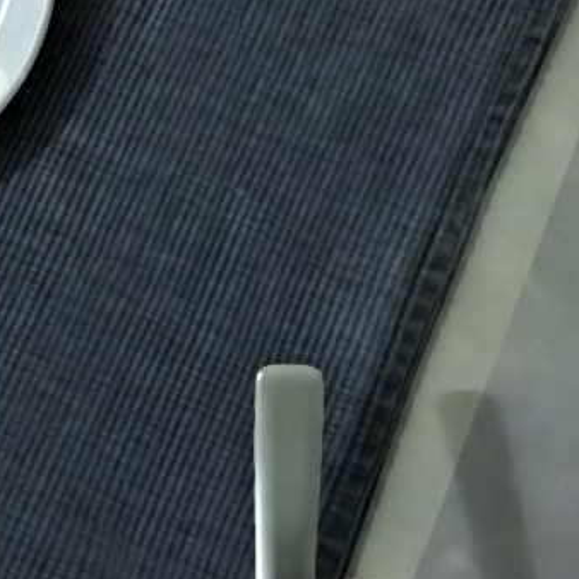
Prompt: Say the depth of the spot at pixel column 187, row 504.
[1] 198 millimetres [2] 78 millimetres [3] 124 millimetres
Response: [1] 198 millimetres

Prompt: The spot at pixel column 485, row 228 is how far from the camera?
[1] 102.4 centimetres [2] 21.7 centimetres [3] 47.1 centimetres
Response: [2] 21.7 centimetres

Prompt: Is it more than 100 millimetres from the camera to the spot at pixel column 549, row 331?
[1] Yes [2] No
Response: [1] Yes

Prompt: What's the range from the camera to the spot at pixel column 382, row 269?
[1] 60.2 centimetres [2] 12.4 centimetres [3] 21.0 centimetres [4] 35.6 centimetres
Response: [3] 21.0 centimetres

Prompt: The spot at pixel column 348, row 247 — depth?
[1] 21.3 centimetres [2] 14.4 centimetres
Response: [1] 21.3 centimetres

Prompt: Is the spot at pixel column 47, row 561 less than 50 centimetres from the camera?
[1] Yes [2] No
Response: [1] Yes

